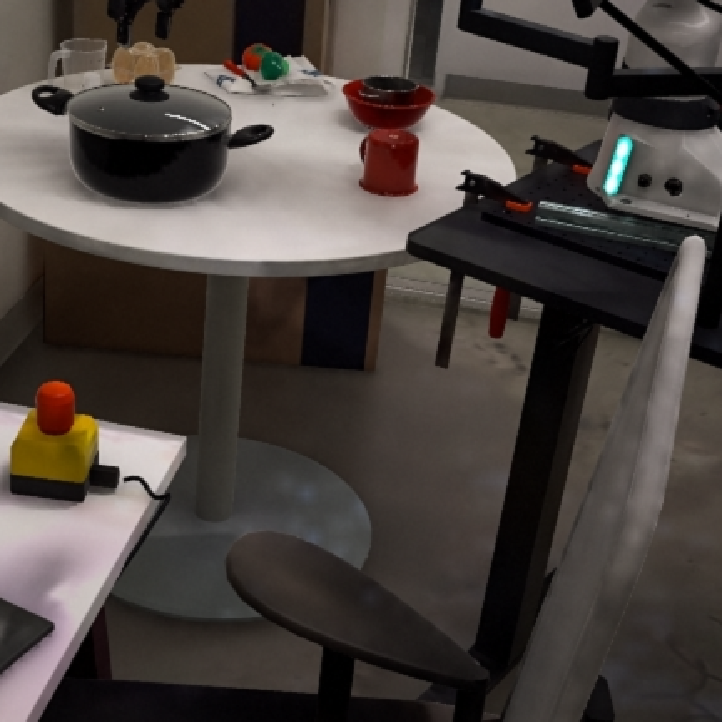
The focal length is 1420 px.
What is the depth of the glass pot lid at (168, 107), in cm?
211.7
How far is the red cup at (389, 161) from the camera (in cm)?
228.1
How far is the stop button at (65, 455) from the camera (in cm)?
140.6
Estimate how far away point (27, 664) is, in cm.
118.1
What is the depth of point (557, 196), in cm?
194.2
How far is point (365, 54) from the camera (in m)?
3.335
